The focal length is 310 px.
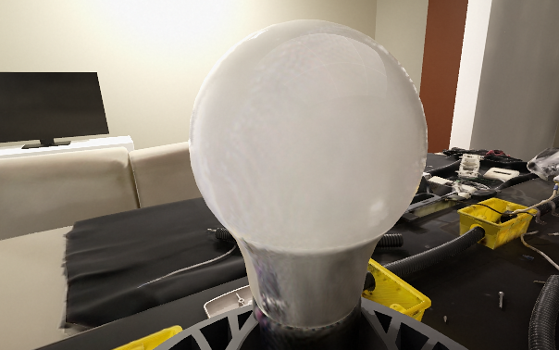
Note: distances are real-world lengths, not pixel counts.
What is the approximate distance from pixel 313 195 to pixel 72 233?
68.1cm

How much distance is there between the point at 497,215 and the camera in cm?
51.3

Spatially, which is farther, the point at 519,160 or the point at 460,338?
the point at 519,160

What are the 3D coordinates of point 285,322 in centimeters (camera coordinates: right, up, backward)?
(0.2, -3.9, -8.2)

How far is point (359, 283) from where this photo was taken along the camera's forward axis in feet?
0.27

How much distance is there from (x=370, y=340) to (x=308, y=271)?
0.03m

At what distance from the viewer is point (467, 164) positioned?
0.83 m

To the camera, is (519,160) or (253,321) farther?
(519,160)

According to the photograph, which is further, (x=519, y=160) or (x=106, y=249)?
(x=519, y=160)

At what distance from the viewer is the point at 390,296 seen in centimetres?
32.7

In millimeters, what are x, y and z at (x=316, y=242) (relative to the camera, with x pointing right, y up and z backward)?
(8, -13, -62)

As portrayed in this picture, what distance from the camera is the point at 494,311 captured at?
1.051 feet

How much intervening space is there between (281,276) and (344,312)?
0.074 ft

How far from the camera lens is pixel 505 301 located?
0.33 m

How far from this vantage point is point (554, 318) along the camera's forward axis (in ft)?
0.93

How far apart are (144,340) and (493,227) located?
0.46m

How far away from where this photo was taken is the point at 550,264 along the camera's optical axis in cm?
39.4
